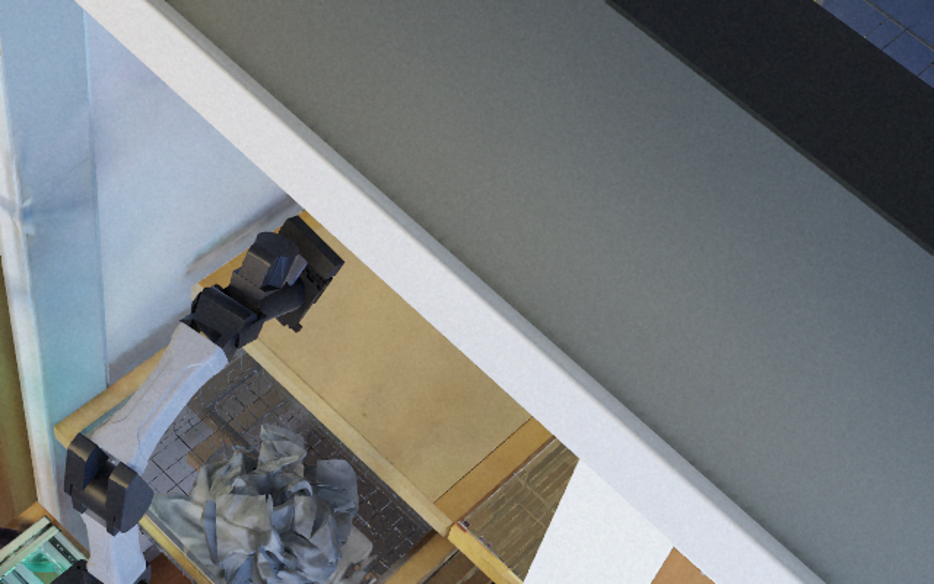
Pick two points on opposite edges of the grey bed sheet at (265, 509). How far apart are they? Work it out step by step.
Physical span: about 24.4 cm
Opposite edges: (210, 487), (345, 542)
Apparent span = sqrt((345 - 210)^2 + (542 - 487)^2) = 146 px
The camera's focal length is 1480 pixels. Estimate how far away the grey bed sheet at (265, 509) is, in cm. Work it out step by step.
Distance from the camera = focal length * physical span / apparent span = 1480 * 24.4 / 146 = 247.3 cm
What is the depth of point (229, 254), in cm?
261.8
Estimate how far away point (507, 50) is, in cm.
107.3
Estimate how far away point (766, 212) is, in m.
0.974
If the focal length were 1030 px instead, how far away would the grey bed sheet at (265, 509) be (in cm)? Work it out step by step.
Distance from the camera = focal length * physical span / apparent span = 1030 * 24.4 / 146 = 172.1 cm
